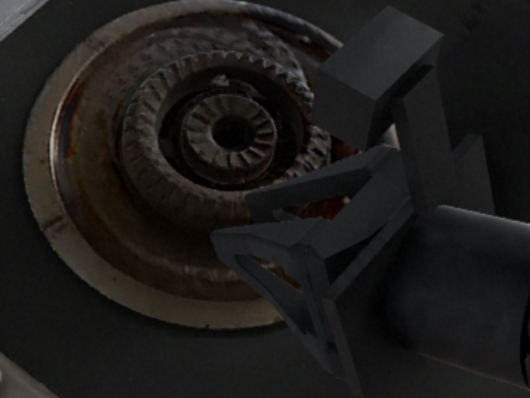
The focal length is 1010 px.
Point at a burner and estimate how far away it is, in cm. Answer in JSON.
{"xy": [167, 200], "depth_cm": 55.2}
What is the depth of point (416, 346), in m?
0.369
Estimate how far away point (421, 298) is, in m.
0.356
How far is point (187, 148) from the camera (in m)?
0.570
